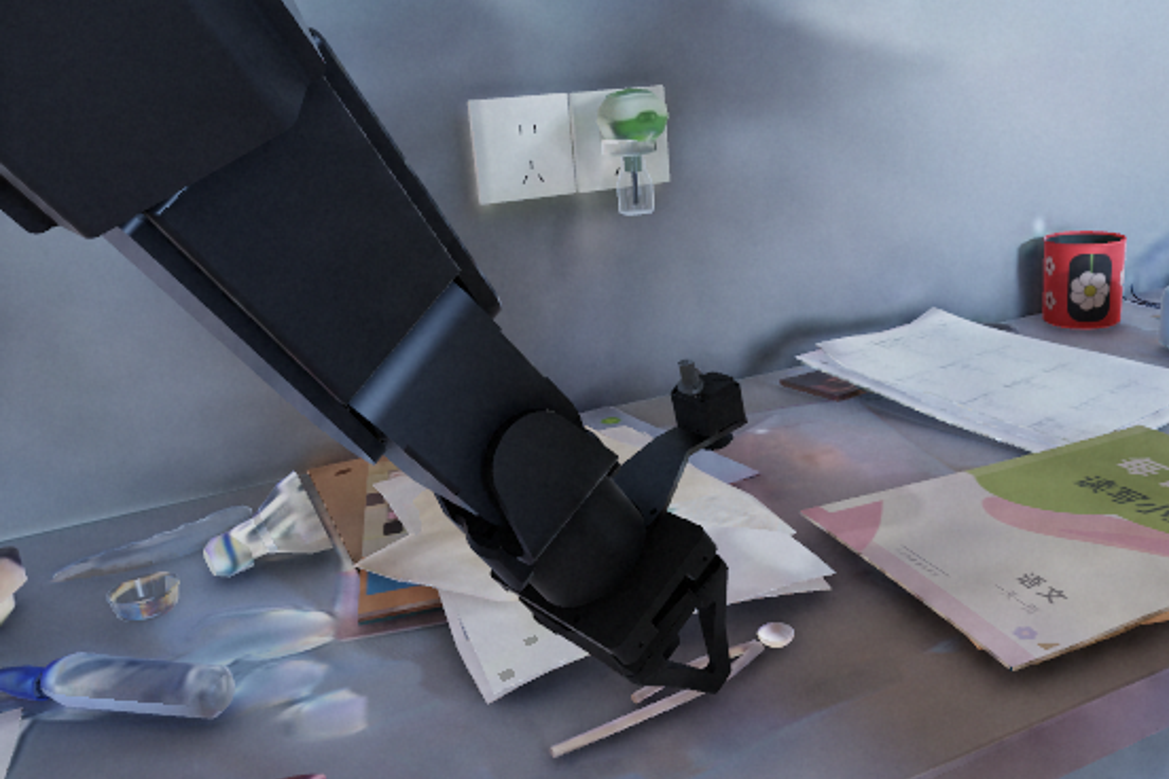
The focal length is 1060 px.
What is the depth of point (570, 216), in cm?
92.9
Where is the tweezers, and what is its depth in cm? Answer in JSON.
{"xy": [676, 699], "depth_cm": 52.1}
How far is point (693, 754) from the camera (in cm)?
48.8
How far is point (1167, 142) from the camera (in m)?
1.24
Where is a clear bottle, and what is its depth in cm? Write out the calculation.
Location: (168, 689)
Endpoints: (38, 676), (234, 694)
Span in pixels = sqrt((234 - 38)**2 + (694 - 676)**2) = 197 px
Real span ~ 10.6 cm
Depth = focal length * real span / span in pixels = 1060 * 10.6 / 197 = 57.0 cm
